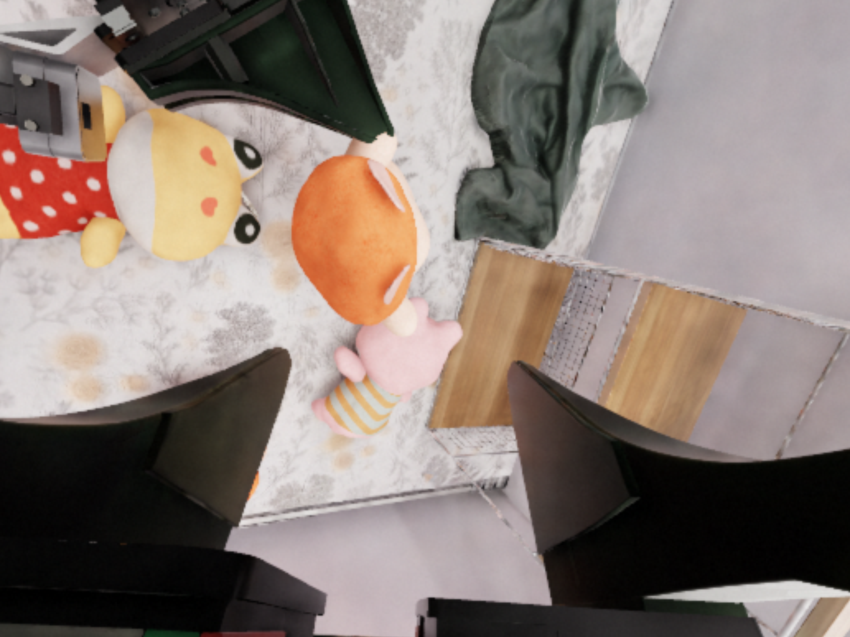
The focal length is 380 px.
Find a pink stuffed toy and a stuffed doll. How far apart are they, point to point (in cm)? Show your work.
Pink stuffed toy: pixel (392, 379), depth ≈ 44.4 cm
Stuffed doll: pixel (356, 265), depth ≈ 19.1 cm
Difference across the image ≈ 9.2 cm
Depth difference = 44.4 - 19.1 = 25.3 cm
Distance = sqrt(difference across the image^2 + depth difference^2) = sqrt(9.2^2 + 25.3^2) = 26.9 cm
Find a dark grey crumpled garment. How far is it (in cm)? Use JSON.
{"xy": [560, 68], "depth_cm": 45.5}
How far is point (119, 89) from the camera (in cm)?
31.6
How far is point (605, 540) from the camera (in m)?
0.083
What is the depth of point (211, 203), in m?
0.303
